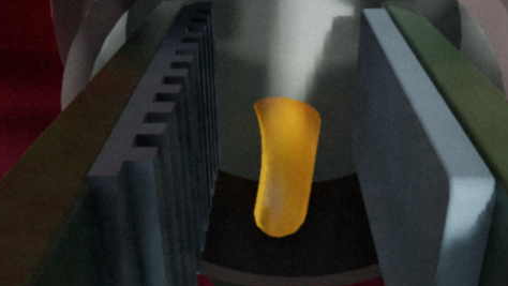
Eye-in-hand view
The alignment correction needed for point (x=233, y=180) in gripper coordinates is 0.8 cm to the left and 2.2 cm down.
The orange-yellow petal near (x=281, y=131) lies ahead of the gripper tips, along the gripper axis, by 1.3 cm.
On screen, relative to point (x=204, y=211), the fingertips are higher.
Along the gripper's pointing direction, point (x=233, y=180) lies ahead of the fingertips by 0.8 cm.
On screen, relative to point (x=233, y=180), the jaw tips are higher.
